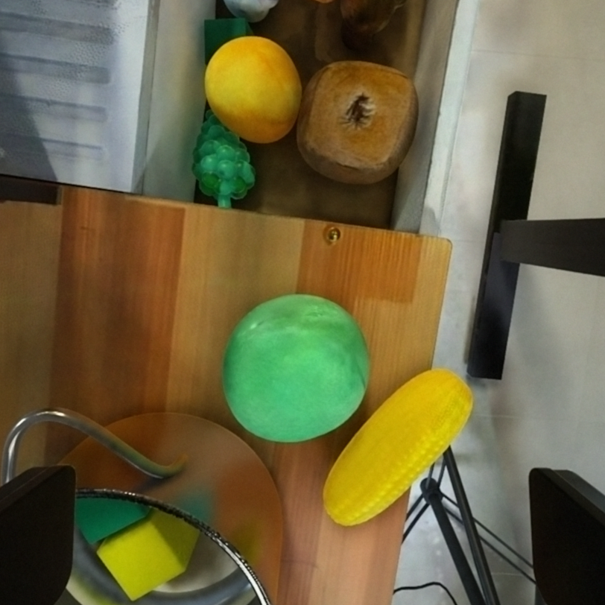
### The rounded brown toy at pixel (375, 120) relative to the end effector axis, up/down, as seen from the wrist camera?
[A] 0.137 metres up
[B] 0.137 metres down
[A]

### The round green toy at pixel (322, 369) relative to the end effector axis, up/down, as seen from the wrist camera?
0.015 metres up

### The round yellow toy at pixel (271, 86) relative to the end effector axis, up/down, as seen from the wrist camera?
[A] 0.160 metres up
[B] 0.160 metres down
[A]

